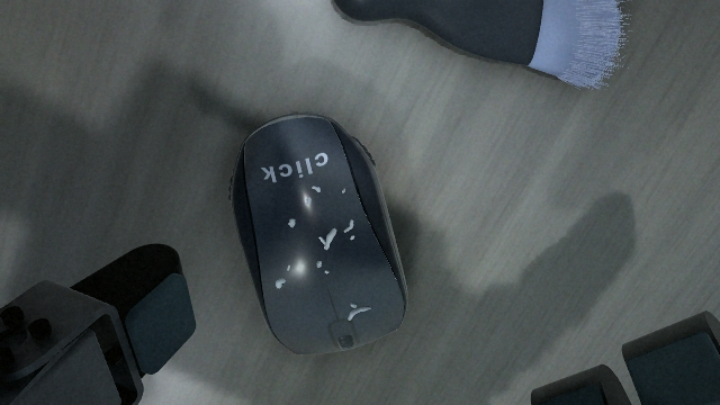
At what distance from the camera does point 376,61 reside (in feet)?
0.583

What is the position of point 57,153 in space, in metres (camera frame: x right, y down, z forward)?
(-0.108, -0.018, 0.177)

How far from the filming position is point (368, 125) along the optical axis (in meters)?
0.185

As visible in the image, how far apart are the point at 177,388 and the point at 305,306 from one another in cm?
8.9

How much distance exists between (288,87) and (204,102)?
1.20 inches

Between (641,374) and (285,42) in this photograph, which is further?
(285,42)

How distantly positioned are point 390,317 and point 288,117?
8.5 cm

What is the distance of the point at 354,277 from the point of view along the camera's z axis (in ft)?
0.556

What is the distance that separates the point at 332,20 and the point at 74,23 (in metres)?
0.085

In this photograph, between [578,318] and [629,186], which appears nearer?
[629,186]

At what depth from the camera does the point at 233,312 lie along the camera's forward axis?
20.7 cm

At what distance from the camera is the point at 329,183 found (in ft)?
0.522

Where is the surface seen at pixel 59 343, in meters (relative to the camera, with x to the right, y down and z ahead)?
(-0.060, 0.028, 0.099)

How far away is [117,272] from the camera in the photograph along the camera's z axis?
0.124 metres

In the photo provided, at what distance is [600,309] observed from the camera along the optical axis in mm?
227

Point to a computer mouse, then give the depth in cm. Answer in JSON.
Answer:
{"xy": [313, 280], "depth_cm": 16.7}

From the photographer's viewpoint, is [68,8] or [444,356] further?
[444,356]

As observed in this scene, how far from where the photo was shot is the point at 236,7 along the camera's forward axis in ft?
0.546
